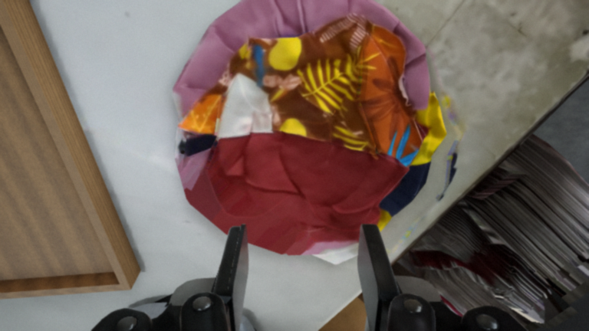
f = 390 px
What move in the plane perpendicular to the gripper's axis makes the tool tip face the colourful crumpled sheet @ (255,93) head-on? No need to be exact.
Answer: left by 3 cm; up by 2 cm
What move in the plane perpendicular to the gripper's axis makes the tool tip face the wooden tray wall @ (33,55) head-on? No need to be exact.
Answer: left by 18 cm; up by 5 cm
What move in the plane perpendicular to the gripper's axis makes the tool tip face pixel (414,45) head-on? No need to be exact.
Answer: right by 8 cm; up by 5 cm
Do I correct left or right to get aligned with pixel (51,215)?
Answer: left
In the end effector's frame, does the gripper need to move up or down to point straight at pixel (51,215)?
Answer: down
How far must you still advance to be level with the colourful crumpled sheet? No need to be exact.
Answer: 14 cm
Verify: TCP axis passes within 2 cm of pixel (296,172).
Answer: nope
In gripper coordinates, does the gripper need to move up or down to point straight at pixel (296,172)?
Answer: down
